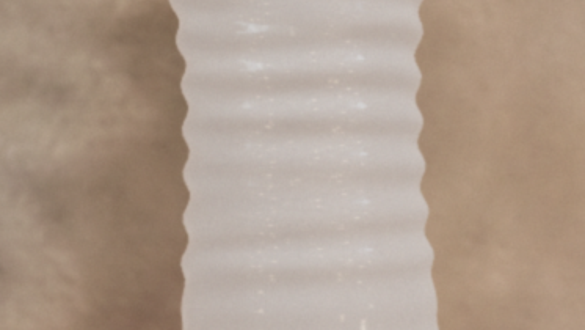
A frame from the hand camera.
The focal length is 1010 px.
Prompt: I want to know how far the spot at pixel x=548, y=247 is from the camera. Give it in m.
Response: 0.253

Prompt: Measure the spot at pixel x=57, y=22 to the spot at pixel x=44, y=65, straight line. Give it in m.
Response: 0.011

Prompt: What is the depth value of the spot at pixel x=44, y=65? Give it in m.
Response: 0.249

